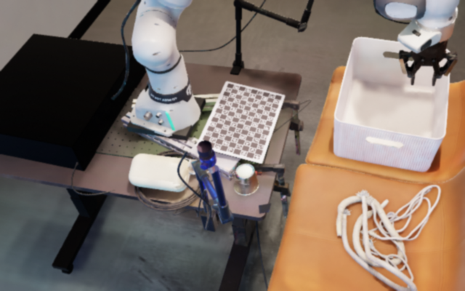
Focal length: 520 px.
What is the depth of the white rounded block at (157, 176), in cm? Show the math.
Actual span ≈ 9.4 cm
Edge pixels: (156, 189), (160, 155)
Span in the image = √((160 - 156)² + (189 - 155)²) = 34 px
Distance = focal length · actual span / span in the image = 520 · 9.4 / 34 = 143.8 cm
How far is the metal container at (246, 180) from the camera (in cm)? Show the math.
Actual span ≈ 9.1 cm
Edge pixels: (246, 163), (246, 195)
Span in the image = 195 - 163 = 32 px
Distance = focal length · actual span / span in the image = 520 · 9.1 / 32 = 147.9 cm
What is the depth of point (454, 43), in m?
2.909
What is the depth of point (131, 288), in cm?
214.2
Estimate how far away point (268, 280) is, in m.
2.092
